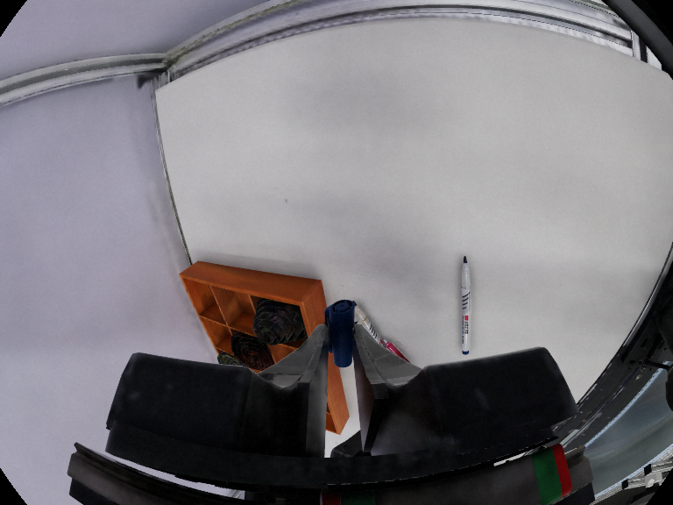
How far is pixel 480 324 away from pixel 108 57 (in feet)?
2.074

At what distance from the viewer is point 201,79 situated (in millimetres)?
281

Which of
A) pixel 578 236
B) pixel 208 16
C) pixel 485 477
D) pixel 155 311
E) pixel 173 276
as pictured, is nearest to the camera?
pixel 485 477

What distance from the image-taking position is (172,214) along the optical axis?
1.497ft

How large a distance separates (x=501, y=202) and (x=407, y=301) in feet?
0.505

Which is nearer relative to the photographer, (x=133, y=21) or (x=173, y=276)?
(x=133, y=21)

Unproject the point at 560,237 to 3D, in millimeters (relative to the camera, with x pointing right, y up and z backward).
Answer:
(213, 15, -201)

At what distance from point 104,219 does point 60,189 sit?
95 mm

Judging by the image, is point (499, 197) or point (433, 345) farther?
point (433, 345)

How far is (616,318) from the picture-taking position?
0.195 m

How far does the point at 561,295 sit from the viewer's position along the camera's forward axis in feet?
0.732

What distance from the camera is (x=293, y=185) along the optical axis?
30.2 centimetres

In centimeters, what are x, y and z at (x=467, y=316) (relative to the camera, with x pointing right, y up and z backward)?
(14.4, -7.1, -27.4)

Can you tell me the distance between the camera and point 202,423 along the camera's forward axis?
0.025 m

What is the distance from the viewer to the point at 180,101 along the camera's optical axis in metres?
0.311

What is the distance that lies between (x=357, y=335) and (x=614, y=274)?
0.953 feet

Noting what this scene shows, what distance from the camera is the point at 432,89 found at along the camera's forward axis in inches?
7.77
